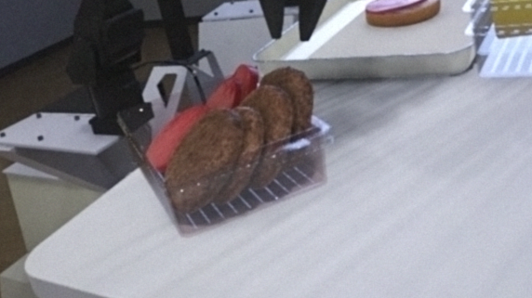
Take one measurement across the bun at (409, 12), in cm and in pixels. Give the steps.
Actual size ≈ 9.3 cm
Edge pixels: (370, 25), (440, 3)
Size in the image = √((440 − 370)² + (25 − 3)²) = 73 px
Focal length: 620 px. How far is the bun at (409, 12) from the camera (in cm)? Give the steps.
Distance from the camera = focal length × actual size ÷ size in the image = 620 × 9.3 ÷ 73 = 79.0 cm
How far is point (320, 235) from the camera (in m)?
0.427
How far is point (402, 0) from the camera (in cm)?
83.3
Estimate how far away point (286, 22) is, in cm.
121.9
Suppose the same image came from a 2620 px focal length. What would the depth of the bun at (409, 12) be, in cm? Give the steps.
Distance from the camera = focal length × actual size ÷ size in the image = 2620 × 9.3 ÷ 73 = 333.8 cm
